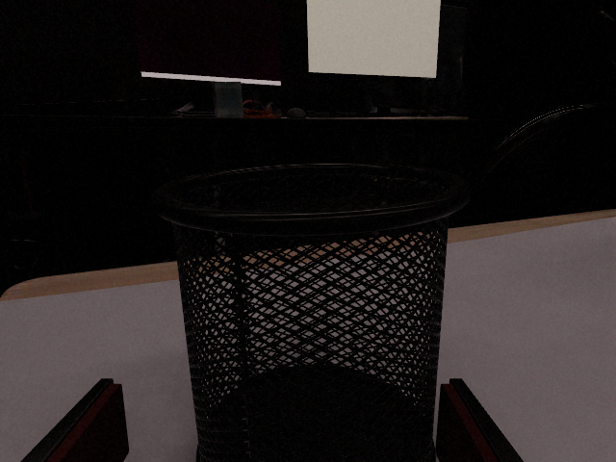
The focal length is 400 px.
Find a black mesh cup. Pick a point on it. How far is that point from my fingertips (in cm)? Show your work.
Where the fingertips would meet: at (281, 417), depth ≈ 11.8 cm
Black mesh cup: at (249, 419), depth ≈ 10.0 cm
Ahead = object depth - fingertip depth = 10.0 - 11.8 = -1.8 cm
Right of the fingertips ≈ -0.7 cm
Down from the fingertips ≈ -0.8 cm
Distance = sqrt(ahead^2 + right^2 + down^2) = sqrt((-1.8)^2 + (-0.7)^2 + (-0.8)^2) = 2.1 cm
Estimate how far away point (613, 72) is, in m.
1.32
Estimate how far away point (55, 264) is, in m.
1.71
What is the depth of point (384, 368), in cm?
9.7
